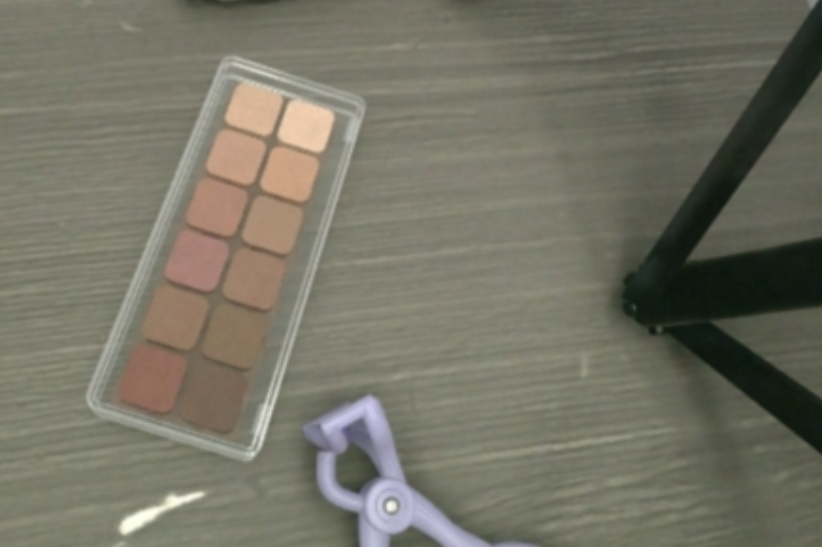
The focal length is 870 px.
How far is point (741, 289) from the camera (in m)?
0.25
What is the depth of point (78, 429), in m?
0.26
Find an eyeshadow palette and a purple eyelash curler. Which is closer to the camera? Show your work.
Eyeshadow palette: pixel (213, 232), depth: about 27.3 cm
Purple eyelash curler: pixel (389, 512), depth: about 24.4 cm
Compare the depths: 24.4 < 27.3
Closer to the camera: purple eyelash curler
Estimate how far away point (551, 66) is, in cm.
33.6
